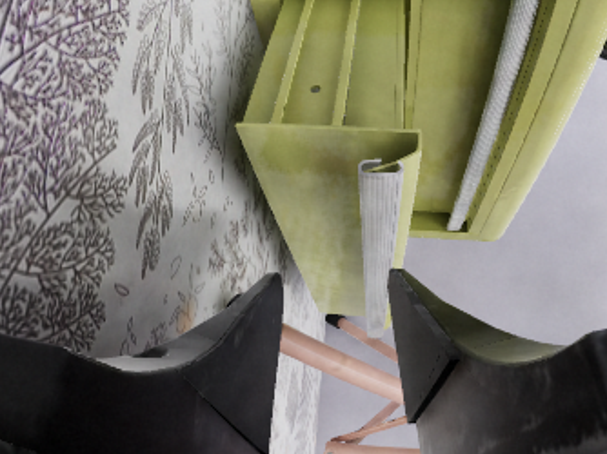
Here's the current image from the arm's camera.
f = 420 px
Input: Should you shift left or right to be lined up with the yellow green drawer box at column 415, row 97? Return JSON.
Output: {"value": "right"}
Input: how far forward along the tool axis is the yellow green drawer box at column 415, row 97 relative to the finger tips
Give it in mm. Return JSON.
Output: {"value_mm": 137}
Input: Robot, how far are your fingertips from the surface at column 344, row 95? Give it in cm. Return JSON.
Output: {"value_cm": 5.7}
